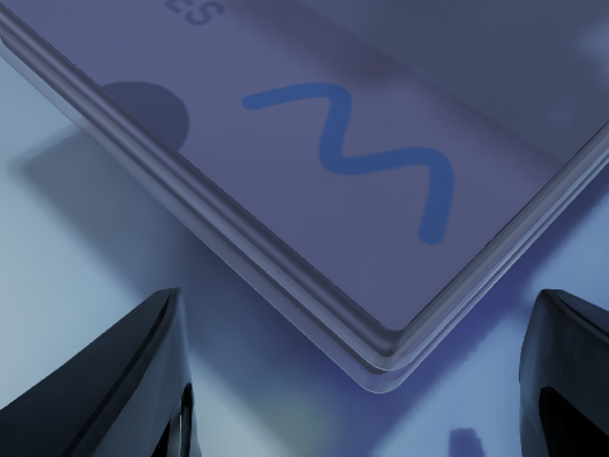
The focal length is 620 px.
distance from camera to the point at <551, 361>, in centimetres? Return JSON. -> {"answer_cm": 7.2}
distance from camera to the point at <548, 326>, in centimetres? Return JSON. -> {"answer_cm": 7.4}
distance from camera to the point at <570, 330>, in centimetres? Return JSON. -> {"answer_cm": 6.9}
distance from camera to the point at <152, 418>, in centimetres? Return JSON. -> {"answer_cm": 5.5}
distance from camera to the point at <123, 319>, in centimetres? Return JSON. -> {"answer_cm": 6.5}
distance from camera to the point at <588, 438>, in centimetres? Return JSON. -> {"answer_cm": 7.2}
